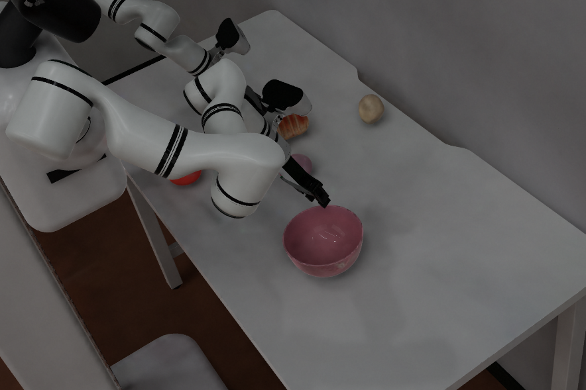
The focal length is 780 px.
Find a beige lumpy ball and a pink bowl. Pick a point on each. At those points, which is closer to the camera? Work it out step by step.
Beige lumpy ball: at (374, 106), depth ≈ 171.8 cm
Pink bowl: at (322, 228), depth ≈ 149.3 cm
Depths: 149.3 < 171.8
Closer to the camera: pink bowl
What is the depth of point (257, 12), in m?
2.31
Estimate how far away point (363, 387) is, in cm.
125.8
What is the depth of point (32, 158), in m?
1.14
